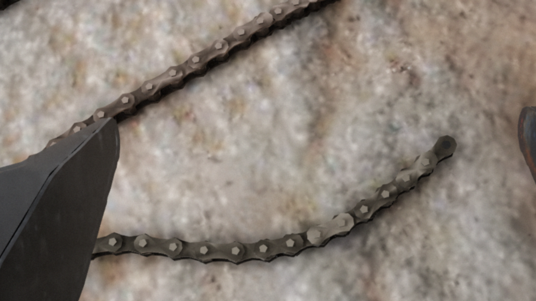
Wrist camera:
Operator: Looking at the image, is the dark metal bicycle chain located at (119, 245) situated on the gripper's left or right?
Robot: left
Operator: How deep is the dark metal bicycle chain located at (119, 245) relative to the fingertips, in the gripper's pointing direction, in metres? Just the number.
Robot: 0.109
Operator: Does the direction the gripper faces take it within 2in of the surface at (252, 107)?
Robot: Nope.
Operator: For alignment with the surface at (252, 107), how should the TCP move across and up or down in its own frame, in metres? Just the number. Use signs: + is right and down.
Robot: (-0.020, 0.071)
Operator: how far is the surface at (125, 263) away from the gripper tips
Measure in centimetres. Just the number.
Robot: 18.0
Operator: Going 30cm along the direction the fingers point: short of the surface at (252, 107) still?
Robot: Nope.
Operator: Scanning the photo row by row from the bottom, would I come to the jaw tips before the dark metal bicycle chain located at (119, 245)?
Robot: Nope.
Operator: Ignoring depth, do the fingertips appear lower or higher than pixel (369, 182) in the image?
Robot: Higher.
